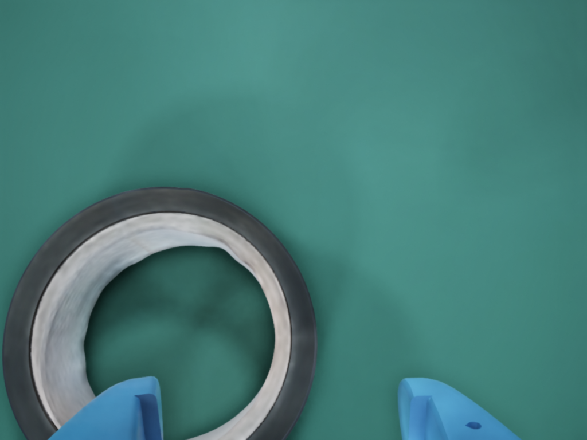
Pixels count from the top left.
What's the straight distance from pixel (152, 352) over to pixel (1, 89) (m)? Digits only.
0.064
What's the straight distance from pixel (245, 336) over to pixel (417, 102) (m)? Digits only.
0.059
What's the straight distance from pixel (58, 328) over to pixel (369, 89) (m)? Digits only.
0.076
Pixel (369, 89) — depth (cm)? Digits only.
13.1
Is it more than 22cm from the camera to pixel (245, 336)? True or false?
false
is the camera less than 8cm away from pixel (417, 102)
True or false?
false
